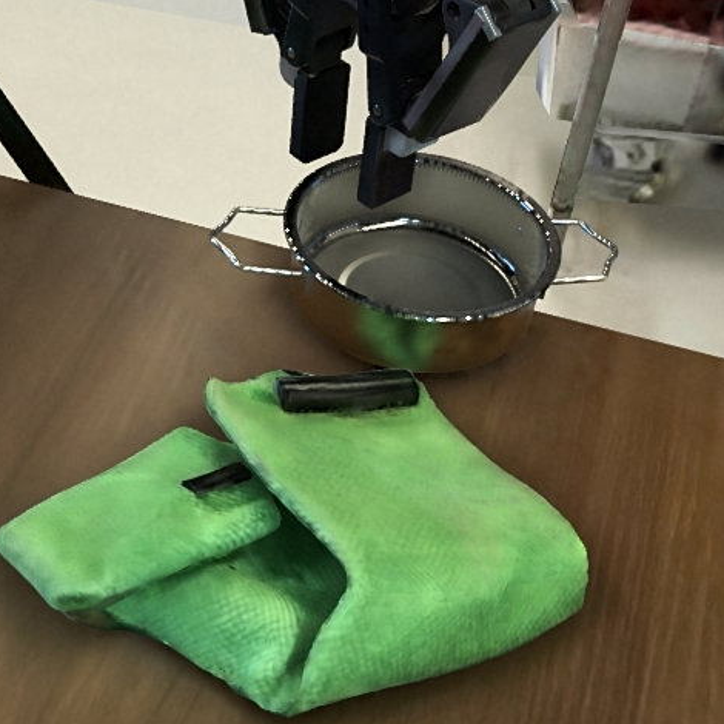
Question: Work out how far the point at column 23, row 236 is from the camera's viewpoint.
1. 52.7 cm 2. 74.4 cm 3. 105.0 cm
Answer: 1

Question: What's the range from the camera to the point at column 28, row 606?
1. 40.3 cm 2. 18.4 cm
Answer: 1

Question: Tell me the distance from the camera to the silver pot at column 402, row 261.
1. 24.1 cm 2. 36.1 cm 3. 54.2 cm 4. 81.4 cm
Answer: 3

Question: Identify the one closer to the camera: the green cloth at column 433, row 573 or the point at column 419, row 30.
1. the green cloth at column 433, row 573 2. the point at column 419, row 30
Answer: 1

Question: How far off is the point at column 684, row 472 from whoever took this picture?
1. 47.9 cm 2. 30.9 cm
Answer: 1

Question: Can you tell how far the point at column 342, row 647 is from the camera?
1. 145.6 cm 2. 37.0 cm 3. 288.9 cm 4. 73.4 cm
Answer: 2

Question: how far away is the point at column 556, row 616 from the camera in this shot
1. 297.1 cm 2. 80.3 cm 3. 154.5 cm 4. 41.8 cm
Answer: 4

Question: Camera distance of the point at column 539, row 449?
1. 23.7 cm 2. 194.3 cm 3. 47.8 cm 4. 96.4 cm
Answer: 3

